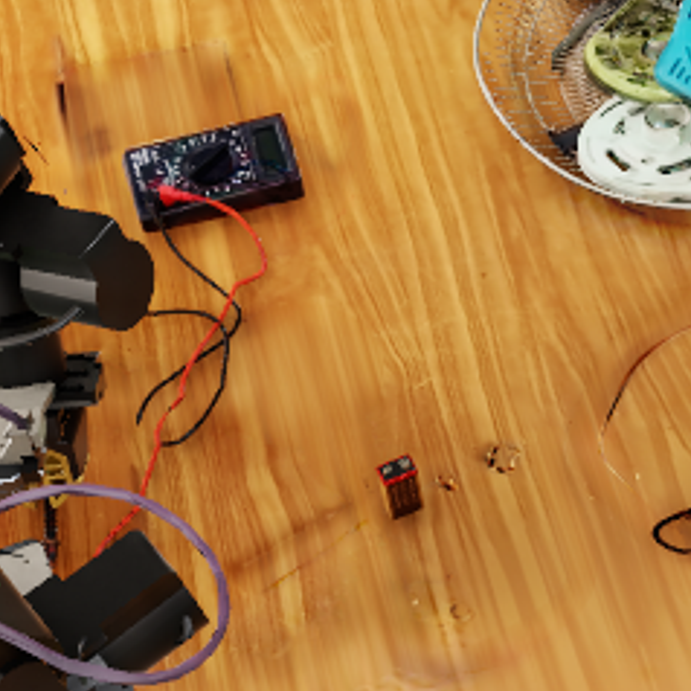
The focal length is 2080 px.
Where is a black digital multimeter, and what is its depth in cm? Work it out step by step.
Location: (216, 155)
Opposite edges: (131, 192), (295, 155)
Size in the image = sqrt((295 - 131)**2 + (192 - 155)**2) = 168 px
Real size ~ 12.5 cm
Depth = focal length * real size / size in the image = 2080 * 12.5 / 168 = 154.8 cm
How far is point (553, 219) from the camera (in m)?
1.550
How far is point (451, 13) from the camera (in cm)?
168.9
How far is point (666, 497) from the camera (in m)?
1.390
